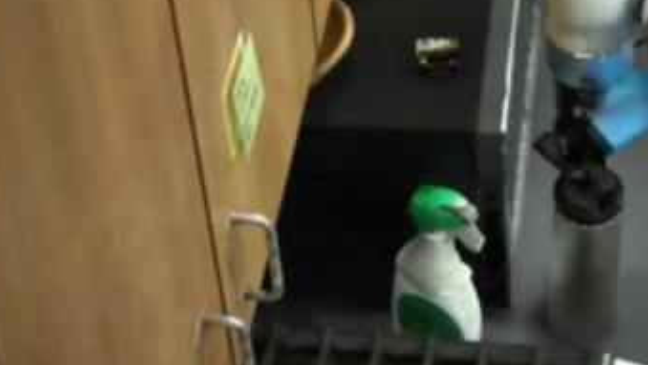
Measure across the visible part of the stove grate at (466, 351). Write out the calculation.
Real size ≈ 36.6 cm
Edge pixels: (264, 351), (604, 351)
Size in the image = 604 − 264 = 340 px
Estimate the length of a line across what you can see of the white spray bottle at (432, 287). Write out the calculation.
Real size ≈ 8.7 cm
Edge pixels: (394, 287), (474, 287)
Size in the image = 474 − 394 = 80 px
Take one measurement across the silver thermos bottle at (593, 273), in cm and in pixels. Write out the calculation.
Real size ≈ 7.3 cm
Edge pixels: (550, 272), (617, 275)
Size in the image = √((617 − 550)² + (275 − 272)²) = 67 px
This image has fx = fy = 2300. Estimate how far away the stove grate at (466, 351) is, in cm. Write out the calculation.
Depth = focal length × real size / size in the image = 2300 × 36.6 / 340 = 247.6 cm
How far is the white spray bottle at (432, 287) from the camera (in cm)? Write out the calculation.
Depth = focal length × real size / size in the image = 2300 × 8.7 / 80 = 250.1 cm
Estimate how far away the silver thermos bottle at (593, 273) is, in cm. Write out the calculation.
Depth = focal length × real size / size in the image = 2300 × 7.3 / 67 = 250.6 cm
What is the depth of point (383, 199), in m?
2.493
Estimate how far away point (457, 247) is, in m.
2.537
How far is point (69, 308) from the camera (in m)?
1.429
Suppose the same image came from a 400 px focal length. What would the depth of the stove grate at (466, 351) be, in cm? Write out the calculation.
Depth = focal length × real size / size in the image = 400 × 36.6 / 340 = 43.1 cm
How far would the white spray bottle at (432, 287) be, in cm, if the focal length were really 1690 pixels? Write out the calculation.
Depth = focal length × real size / size in the image = 1690 × 8.7 / 80 = 183.8 cm
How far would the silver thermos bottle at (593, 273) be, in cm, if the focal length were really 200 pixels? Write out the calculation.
Depth = focal length × real size / size in the image = 200 × 7.3 / 67 = 21.8 cm
